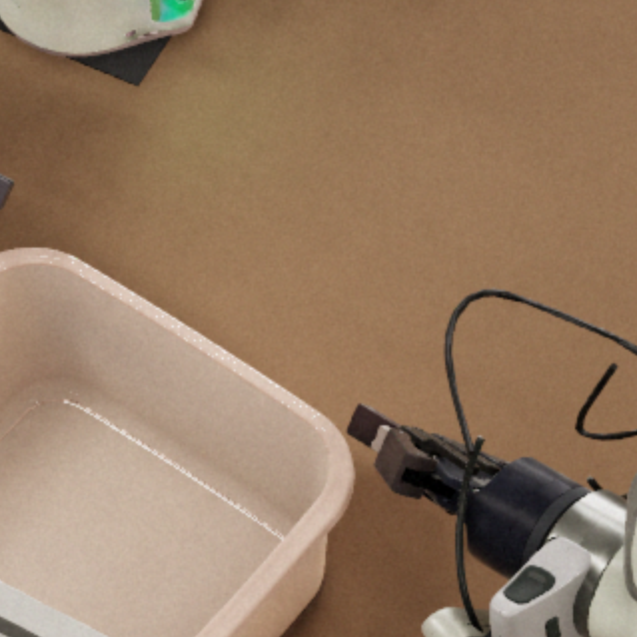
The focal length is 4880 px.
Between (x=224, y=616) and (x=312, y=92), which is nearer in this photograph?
(x=224, y=616)

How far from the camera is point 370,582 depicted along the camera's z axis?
335.2 cm

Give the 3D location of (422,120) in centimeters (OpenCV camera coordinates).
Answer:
(7.6, -14.4, 355.9)

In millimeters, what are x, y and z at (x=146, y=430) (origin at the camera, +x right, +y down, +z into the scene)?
(-120, 78, 3419)

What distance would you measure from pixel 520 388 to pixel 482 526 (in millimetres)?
365

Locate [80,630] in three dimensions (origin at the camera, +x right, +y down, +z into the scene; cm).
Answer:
(-9.4, 12.4, 193.4)

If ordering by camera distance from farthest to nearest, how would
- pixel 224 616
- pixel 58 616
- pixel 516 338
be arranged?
pixel 516 338, pixel 224 616, pixel 58 616

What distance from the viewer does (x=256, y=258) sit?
137.93 inches

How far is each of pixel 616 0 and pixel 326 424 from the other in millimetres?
510

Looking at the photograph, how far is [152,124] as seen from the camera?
140.68 inches

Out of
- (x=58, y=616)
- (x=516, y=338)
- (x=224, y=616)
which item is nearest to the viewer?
(x=58, y=616)

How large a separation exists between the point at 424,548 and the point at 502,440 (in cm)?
10.1

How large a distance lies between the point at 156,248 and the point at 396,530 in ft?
0.97

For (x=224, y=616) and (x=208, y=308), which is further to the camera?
(x=208, y=308)

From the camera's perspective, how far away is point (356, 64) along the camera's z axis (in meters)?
3.59

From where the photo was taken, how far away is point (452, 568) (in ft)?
11.00

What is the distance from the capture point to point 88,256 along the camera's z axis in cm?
351.4

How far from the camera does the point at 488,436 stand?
340.9 centimetres

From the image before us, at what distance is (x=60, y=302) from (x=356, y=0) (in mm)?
392

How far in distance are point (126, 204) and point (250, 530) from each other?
0.29 m

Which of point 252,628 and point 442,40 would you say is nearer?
point 252,628

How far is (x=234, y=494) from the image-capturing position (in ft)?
11.12

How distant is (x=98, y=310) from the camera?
3353 millimetres
